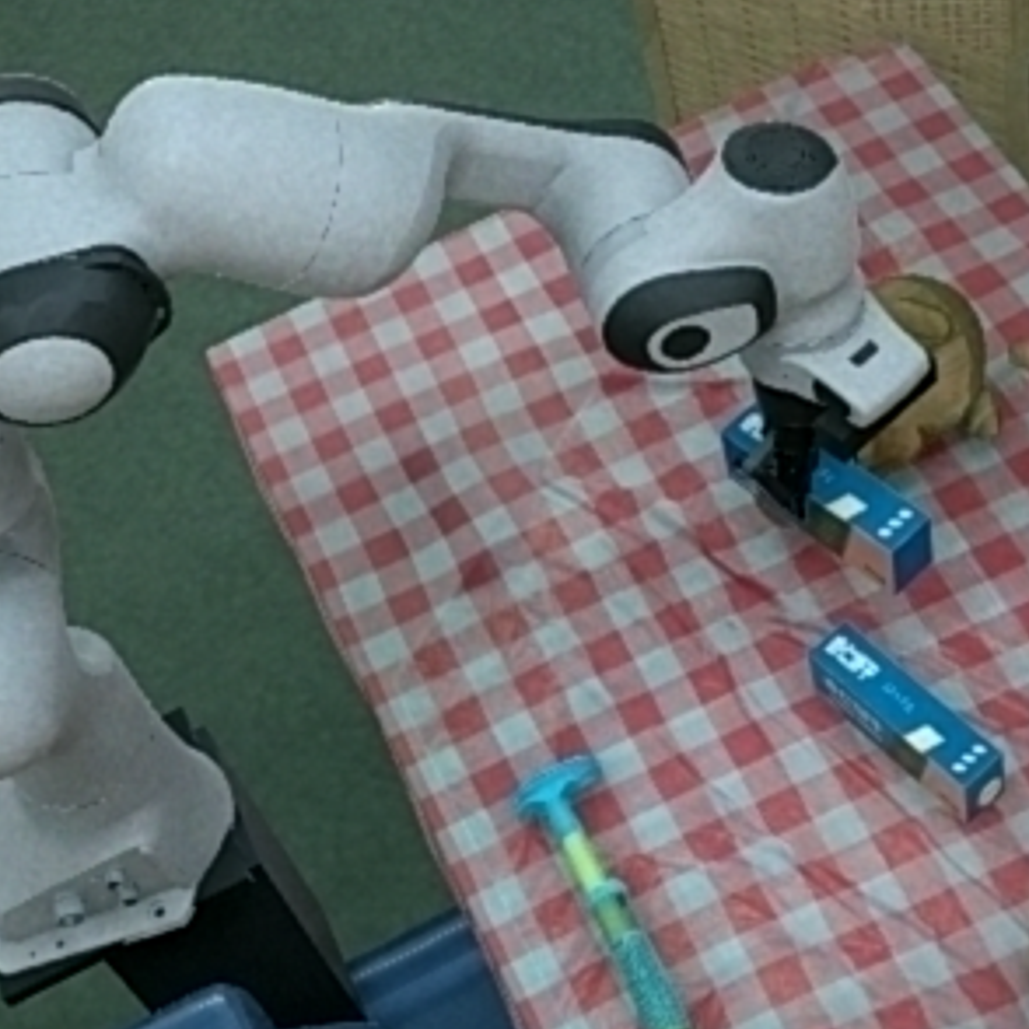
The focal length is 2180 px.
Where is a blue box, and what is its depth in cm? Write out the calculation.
Pixel: (950, 750)
Edges: (819, 643), (996, 799)
Apparent span = sqrt((996 - 819)**2 + (799 - 643)**2) = 236 px
True span ~ 17.0 cm
Distance = focal length * true span / apparent span = 2180 * 17.0 / 236 = 157.0 cm
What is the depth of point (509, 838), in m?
1.647
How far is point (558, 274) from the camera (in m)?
1.975
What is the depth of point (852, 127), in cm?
201.5
